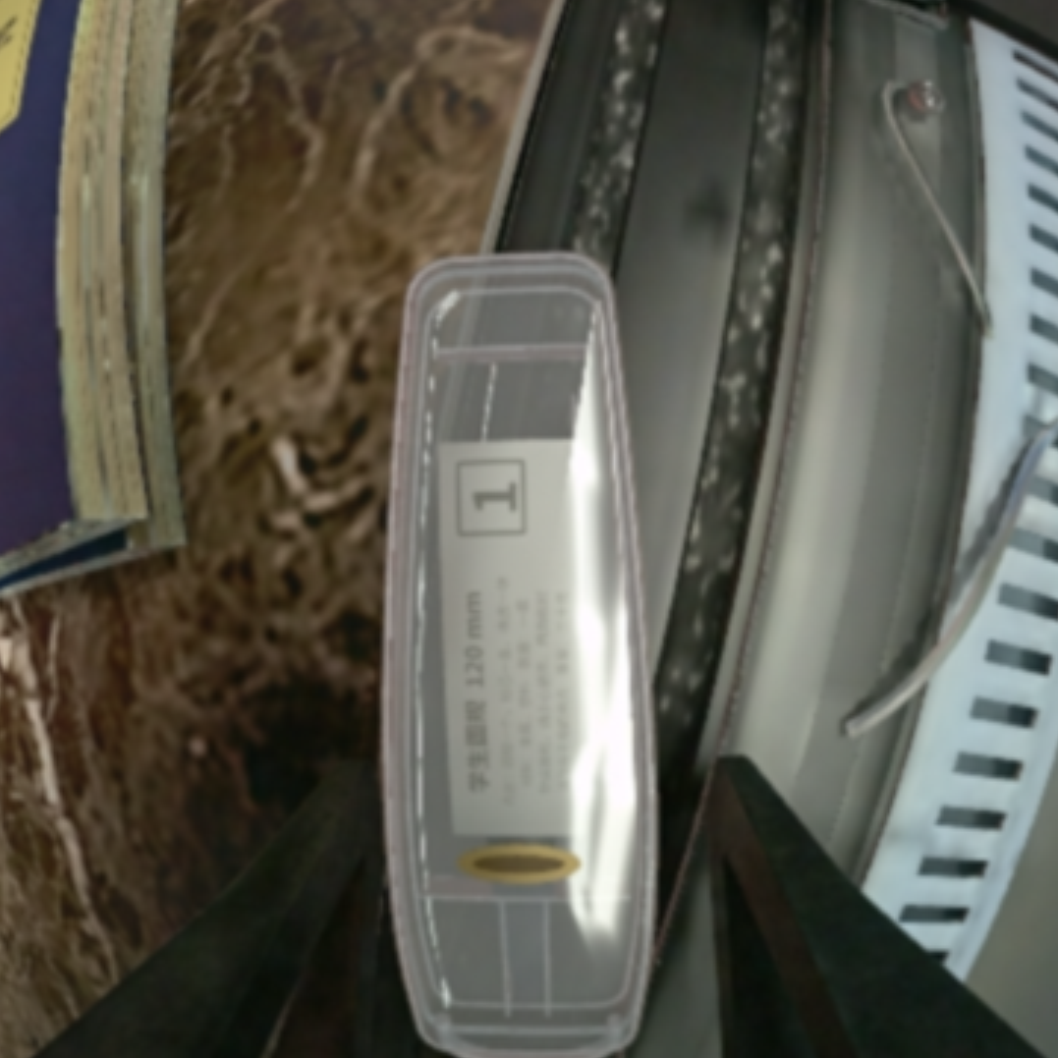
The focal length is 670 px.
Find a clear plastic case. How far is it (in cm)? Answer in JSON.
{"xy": [567, 968], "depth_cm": 9.9}
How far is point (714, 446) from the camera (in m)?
0.109
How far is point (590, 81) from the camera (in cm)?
9.8
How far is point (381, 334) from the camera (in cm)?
10.6
